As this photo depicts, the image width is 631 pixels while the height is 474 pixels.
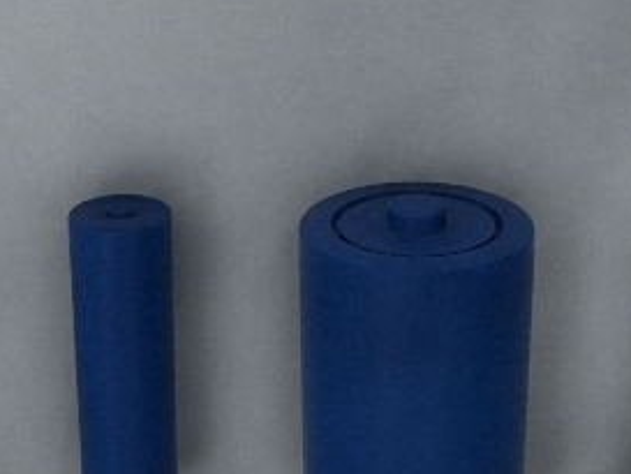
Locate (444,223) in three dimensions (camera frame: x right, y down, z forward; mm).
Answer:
(18, -2, 197)

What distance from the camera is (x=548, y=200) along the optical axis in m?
0.21

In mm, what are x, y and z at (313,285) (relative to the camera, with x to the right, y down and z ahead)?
(0, 7, 194)

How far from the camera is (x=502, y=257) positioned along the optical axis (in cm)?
18.8

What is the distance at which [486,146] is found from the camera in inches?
8.32

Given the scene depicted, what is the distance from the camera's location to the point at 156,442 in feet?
0.72

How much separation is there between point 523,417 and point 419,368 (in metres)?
0.02

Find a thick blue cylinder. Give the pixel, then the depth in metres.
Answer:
(442, 290), 0.185 metres

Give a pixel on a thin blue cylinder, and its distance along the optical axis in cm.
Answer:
[125,237], 20.4 cm

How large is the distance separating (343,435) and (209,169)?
0.152ft

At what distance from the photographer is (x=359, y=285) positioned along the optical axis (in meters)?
0.19

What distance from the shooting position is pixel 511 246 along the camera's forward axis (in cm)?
19.0

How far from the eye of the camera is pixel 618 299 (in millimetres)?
220

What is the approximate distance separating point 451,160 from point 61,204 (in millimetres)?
60

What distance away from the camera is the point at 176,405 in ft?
0.73
